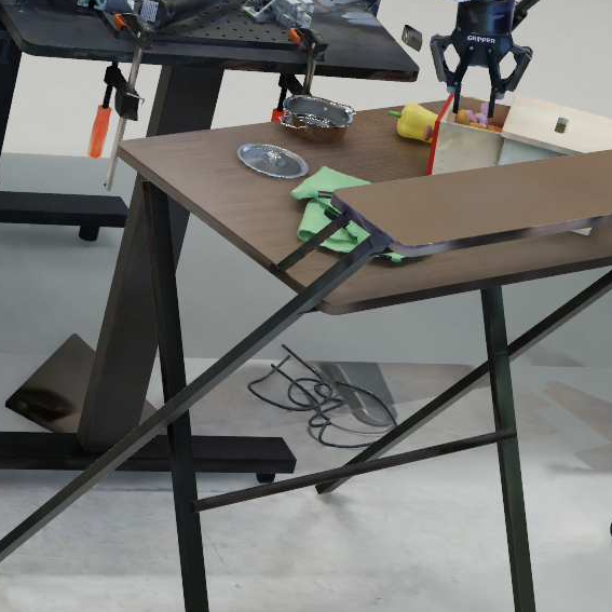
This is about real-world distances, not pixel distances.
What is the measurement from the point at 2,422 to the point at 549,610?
35.01 inches

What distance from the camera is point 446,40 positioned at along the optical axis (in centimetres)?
430.7

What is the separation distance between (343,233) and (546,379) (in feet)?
4.842

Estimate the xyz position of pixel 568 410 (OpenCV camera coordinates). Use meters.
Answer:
(0.445, 0.178, 5.449)

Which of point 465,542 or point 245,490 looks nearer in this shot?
point 245,490

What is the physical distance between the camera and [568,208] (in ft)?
13.285

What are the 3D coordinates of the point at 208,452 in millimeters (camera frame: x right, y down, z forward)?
(-148, 224, 4901)

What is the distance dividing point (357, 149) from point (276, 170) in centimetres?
17.5

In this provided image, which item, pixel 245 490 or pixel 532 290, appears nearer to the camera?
pixel 245 490

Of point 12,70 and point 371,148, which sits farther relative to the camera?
point 12,70

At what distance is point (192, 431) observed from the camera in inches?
200.02

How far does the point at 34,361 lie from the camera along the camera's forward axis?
16.955ft

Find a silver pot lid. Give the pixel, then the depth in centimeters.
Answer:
[257, 155], 428.1 centimeters

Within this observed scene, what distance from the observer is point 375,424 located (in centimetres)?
524.2

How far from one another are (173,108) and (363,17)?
1.142 ft

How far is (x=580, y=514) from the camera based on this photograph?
5130 millimetres

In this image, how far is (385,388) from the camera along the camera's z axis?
5.368 metres

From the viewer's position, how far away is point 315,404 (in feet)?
17.206
